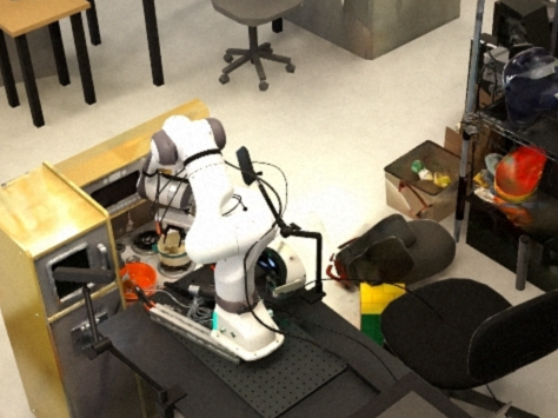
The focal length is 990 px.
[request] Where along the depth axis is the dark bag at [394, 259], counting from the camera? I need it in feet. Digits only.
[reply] 12.6
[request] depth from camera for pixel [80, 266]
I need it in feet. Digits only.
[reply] 9.9
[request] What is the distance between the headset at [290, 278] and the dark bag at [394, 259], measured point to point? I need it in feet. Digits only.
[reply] 3.2
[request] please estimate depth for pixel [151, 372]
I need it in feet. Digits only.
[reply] 9.4
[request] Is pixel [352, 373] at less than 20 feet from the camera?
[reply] yep
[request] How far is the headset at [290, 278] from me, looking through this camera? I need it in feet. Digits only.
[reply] 9.7
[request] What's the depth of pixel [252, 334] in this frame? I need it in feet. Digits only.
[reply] 9.1
